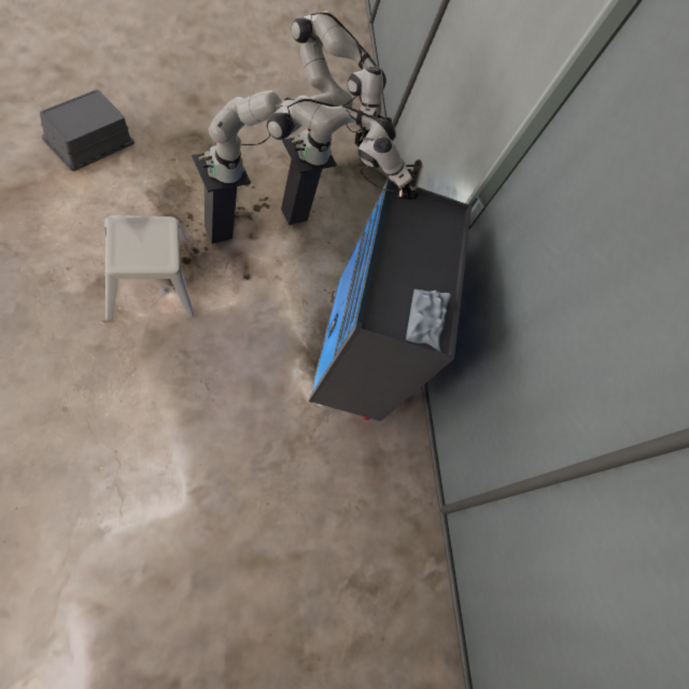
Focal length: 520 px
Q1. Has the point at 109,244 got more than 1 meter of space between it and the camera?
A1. yes

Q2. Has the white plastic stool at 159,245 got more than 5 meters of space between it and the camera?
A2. no

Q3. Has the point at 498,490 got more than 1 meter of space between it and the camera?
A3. yes

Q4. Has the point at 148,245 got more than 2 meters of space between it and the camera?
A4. yes

